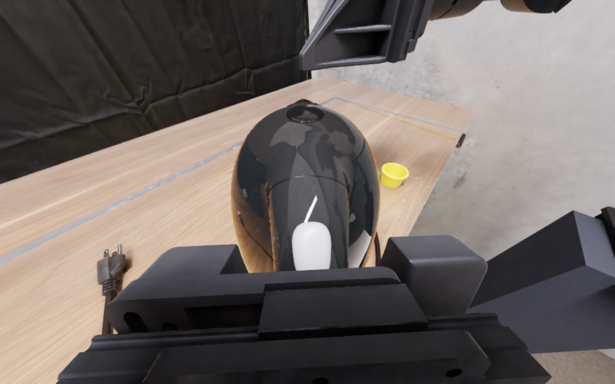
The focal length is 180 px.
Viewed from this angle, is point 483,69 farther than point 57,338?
Yes

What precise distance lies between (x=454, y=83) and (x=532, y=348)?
81.6 centimetres

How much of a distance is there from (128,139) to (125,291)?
71.7 cm

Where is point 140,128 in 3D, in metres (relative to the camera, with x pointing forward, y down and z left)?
(0.541, -0.188, 0.497)

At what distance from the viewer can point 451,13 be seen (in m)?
0.185

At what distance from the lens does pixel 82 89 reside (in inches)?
17.01

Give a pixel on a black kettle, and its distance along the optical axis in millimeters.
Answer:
[279, 211], 86 millimeters

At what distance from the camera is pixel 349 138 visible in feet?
0.390

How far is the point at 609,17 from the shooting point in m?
0.442

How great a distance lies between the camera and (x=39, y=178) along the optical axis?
0.418m

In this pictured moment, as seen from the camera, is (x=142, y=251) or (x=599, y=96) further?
(x=599, y=96)

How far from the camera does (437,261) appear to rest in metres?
0.043

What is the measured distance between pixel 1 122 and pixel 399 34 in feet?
2.412

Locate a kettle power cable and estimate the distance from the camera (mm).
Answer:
(111, 275), 250 mm

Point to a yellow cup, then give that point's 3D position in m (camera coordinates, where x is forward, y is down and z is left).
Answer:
(390, 180), at (0.380, -0.024, -0.174)

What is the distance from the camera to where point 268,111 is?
680mm

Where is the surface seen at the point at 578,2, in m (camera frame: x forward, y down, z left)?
(0.456, -0.476, -0.678)

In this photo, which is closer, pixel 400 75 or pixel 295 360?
pixel 295 360

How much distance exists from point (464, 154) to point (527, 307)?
61.3 cm

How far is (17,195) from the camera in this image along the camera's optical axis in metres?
0.380
